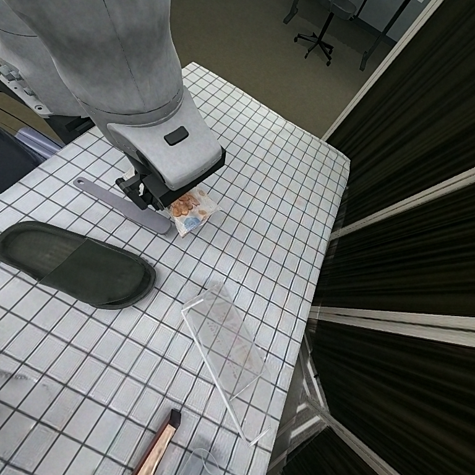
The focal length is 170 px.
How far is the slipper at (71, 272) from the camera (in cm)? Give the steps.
True size: about 10.8 cm
Edge pixels: (64, 293), (86, 236)
Size in the image = sqrt((86 - 64)^2 + (293 - 236)^2) = 61 px
Distance from the camera = focal length * true size / size in the image = 170 * 10.8 / 61 = 30.1 cm
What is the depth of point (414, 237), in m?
0.642
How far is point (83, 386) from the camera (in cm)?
27.9
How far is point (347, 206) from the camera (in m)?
0.995
